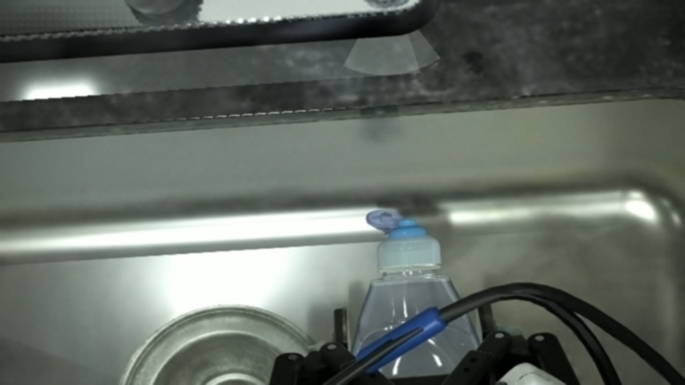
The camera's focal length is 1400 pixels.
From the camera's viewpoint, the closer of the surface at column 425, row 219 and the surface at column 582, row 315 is the surface at column 582, row 315.
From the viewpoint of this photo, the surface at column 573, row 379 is 0.613 m away.
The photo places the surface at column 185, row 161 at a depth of 0.698 m.
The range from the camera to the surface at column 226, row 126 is 0.644 m.
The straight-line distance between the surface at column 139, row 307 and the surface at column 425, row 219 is 0.163 m.
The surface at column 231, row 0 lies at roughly 0.619 m from the camera.
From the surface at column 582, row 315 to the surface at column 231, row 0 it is 0.206 m.
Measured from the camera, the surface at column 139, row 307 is 0.762 m away.
